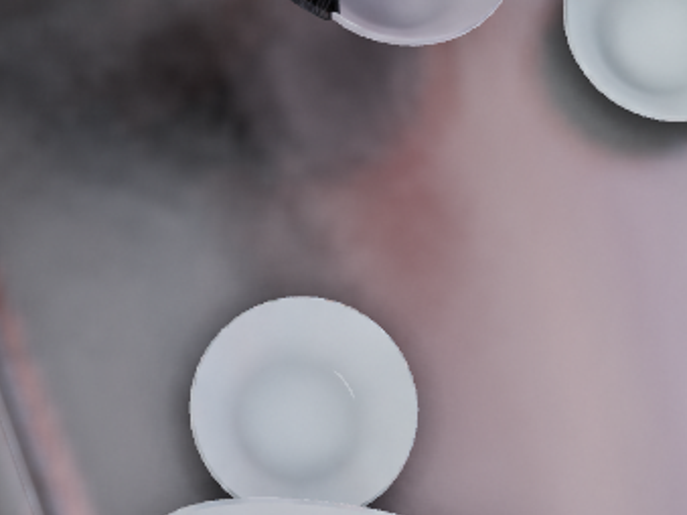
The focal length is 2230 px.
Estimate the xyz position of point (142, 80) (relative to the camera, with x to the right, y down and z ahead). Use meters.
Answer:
(-0.066, -0.058, 0.733)

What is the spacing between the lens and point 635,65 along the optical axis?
752 millimetres

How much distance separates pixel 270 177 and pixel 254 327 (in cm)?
5.7

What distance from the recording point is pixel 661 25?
757 millimetres

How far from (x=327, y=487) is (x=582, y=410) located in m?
0.089

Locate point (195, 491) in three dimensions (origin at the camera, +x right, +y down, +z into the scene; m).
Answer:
(-0.047, 0.074, 0.702)

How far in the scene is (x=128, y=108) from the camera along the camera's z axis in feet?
2.395

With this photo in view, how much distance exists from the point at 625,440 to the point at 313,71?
0.518ft

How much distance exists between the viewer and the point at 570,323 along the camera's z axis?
73.2 cm

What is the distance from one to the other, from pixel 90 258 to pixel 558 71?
0.554 ft

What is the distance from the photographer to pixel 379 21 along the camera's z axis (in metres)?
0.697

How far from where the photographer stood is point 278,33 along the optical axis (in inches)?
29.26

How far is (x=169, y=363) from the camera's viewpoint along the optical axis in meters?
0.711

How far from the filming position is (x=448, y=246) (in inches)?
28.86

